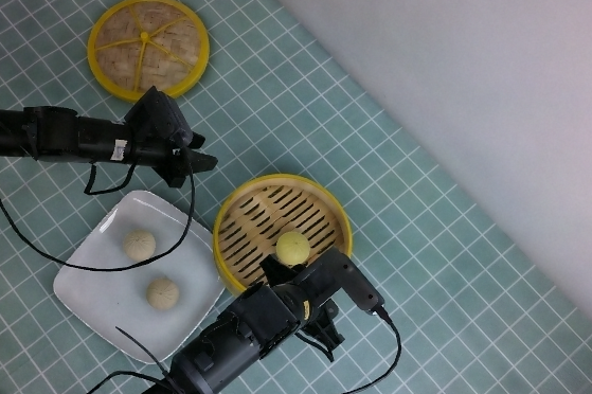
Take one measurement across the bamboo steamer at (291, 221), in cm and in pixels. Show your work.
Physical size: about 22.2 cm
Opposite edges: (212, 249), (340, 205)
Apparent size = sqrt((340 - 212)^2 + (249 - 205)^2) = 135 px
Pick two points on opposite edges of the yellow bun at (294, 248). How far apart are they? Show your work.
Physical size: about 5.3 cm
Opposite edges: (276, 248), (310, 248)
Apparent size = 310 - 276 = 34 px
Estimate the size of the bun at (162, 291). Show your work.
Physical size: about 5.2 cm
Opposite edges: (162, 277), (162, 310)
Apparent size = 310 - 277 = 33 px
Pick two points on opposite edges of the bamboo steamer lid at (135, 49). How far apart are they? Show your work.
Physical size: about 21.9 cm
Opposite edges: (88, 56), (208, 40)
Apparent size = sqrt((208 - 88)^2 + (56 - 40)^2) = 121 px
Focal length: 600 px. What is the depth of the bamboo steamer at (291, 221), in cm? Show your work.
Depth = focal length * physical size / apparent size = 600 * 22.2 / 135 = 98.7 cm
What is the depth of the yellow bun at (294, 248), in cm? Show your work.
Depth = focal length * physical size / apparent size = 600 * 5.3 / 34 = 93.5 cm
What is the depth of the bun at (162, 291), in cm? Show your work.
Depth = focal length * physical size / apparent size = 600 * 5.2 / 33 = 94.5 cm
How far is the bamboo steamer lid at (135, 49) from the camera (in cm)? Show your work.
Depth = focal length * physical size / apparent size = 600 * 21.9 / 121 = 108.6 cm
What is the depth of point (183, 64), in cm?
108.8
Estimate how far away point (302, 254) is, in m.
0.942
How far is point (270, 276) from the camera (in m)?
0.774
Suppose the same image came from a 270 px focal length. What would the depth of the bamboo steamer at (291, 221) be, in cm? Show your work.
Depth = focal length * physical size / apparent size = 270 * 22.2 / 135 = 44.4 cm
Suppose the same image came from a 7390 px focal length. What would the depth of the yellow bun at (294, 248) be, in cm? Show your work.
Depth = focal length * physical size / apparent size = 7390 * 5.3 / 34 = 1152.0 cm
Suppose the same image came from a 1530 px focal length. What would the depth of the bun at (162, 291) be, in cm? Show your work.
Depth = focal length * physical size / apparent size = 1530 * 5.2 / 33 = 241.1 cm
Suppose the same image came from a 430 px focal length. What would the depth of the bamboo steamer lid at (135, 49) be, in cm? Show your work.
Depth = focal length * physical size / apparent size = 430 * 21.9 / 121 = 77.8 cm
